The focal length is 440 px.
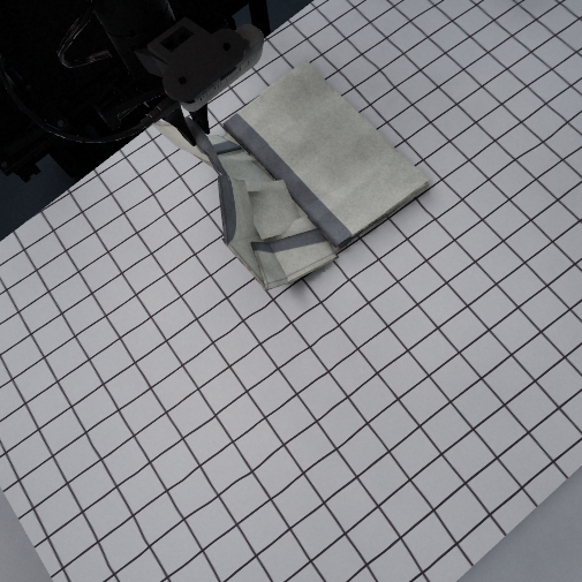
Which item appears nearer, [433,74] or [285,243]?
[285,243]

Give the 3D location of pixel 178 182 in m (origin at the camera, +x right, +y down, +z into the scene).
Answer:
(-0.165, -0.156, 0.662)

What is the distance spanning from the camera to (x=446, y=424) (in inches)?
20.55

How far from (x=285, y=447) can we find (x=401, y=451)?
13.9cm

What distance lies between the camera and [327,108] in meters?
0.671

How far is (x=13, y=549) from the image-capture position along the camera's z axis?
1.592 ft

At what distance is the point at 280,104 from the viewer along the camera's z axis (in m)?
0.674

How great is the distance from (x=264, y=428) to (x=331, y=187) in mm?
337

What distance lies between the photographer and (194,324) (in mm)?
589

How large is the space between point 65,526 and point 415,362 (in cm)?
47.0

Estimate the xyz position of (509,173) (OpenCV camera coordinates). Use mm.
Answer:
(303, -161, 624)

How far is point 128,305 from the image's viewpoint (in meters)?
0.605

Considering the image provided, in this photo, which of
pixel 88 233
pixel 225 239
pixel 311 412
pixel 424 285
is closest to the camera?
pixel 225 239

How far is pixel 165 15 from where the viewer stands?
37.3 cm

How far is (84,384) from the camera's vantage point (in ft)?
1.883

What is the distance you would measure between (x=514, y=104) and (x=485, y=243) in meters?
0.227

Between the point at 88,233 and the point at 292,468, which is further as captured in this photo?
the point at 88,233
